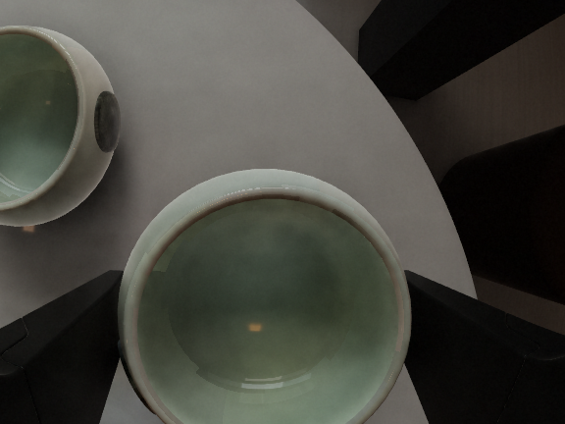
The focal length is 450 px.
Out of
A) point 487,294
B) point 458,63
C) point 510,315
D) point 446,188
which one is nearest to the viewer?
point 510,315

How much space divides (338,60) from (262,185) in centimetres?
10.0

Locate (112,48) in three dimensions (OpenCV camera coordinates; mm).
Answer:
(-63, -62, 155)

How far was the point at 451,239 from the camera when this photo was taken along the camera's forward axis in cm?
17.2

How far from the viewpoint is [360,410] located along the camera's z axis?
0.088m

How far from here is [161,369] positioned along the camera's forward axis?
10.6 centimetres

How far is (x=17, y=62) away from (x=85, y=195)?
0.060m

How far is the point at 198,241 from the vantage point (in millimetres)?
116

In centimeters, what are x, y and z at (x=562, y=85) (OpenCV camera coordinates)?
(74.3, -31.5, 101.0)

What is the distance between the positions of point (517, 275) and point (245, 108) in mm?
657

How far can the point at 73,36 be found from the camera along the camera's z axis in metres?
0.153

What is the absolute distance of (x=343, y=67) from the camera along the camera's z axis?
0.166m

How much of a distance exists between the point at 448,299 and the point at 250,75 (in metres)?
0.109

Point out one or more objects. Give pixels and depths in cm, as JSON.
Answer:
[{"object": "tea cup", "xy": [266, 310], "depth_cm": 12.2}, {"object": "dark brown cylinder", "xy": [563, 246], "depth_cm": 57.5}]

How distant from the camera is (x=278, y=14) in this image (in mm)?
163

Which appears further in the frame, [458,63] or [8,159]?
[458,63]

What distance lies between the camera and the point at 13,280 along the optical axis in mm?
150

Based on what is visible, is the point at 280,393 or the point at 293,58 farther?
the point at 293,58
